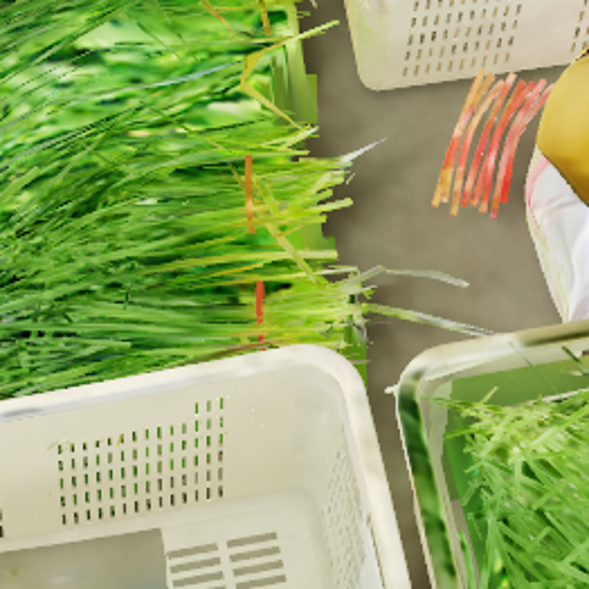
Taking depth into account, point [410, 430] and point [448, 365] are eight centimetres apart.
The segment joining point [162, 61] and point [102, 297] has a length of twenty-eight centimetres.
The 3D distance between point [470, 461] and point [378, 515] comes to eleven centimetres.
Point [410, 430] sits four hundred thirty-one centimetres from the camera.
